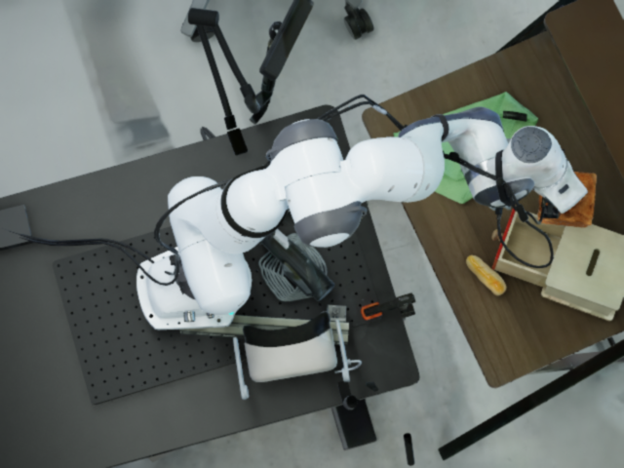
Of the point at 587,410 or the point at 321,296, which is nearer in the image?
the point at 321,296

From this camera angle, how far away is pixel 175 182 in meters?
4.125

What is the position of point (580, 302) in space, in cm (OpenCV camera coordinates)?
(53.2, 13.6, 403.8)

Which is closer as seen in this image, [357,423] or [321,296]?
[321,296]

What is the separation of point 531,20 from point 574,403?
0.939 meters

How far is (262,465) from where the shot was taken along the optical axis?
472.7cm

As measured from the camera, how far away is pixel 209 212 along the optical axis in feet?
11.584

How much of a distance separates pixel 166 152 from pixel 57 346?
0.451m

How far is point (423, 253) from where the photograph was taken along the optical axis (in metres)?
4.834

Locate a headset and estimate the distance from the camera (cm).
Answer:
[314,347], 391.7 cm

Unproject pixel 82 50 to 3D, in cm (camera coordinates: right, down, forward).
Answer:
(-55.8, -44.7, 496.0)

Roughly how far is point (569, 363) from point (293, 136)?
118.5 cm

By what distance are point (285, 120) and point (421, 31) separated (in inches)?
35.49

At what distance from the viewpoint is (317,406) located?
4.025 m

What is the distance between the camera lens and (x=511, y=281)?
4.092m

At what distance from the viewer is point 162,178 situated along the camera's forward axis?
4127 millimetres

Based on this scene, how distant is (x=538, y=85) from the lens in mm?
4186

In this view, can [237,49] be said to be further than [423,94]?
Yes
